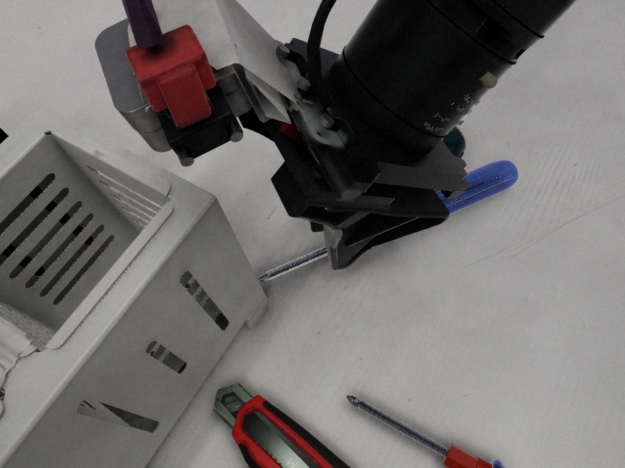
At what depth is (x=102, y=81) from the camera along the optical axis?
425 mm

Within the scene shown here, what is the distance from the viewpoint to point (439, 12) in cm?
16.4

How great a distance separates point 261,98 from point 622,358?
0.261 metres

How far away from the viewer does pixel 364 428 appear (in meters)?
0.279

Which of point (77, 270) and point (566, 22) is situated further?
point (566, 22)

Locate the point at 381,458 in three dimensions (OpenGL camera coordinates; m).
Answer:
(0.039, -0.126, -0.271)

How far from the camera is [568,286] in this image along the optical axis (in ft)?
1.009

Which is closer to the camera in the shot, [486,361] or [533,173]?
[486,361]

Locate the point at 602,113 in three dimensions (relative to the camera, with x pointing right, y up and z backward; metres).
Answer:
(0.219, 0.091, -0.367)

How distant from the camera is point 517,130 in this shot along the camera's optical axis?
14.42 inches

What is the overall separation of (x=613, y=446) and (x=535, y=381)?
0.160 feet

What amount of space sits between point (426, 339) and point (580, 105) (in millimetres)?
225

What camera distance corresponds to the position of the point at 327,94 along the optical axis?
182 mm

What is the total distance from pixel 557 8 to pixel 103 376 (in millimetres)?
212

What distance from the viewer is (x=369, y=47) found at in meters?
0.183

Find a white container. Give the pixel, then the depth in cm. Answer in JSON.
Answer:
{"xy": [129, 333], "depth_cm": 19.3}

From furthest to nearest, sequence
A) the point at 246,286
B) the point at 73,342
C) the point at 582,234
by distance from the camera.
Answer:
the point at 582,234 > the point at 246,286 > the point at 73,342

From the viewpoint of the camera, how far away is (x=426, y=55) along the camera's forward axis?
6.77 inches
